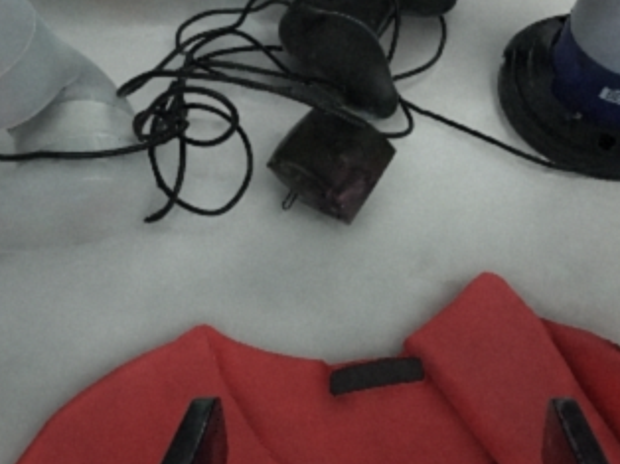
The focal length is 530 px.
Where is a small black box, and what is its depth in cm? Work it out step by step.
Location: (350, 166)
Opposite edges: (282, 137), (371, 193)
Span in pixels = sqrt((371 - 282)^2 + (193 - 137)^2) = 105 px
Physical span ≈ 6.6 cm
Depth = focal length * physical span / span in pixels = 530 * 6.6 / 105 = 33.3 cm
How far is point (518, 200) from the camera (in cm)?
36.4
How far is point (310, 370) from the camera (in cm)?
30.1
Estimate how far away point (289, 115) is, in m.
0.396
